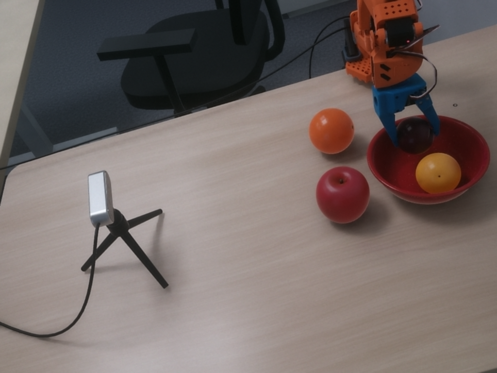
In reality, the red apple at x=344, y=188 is 7.3 centimetres wide.
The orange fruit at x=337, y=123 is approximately 7.1 centimetres in width.
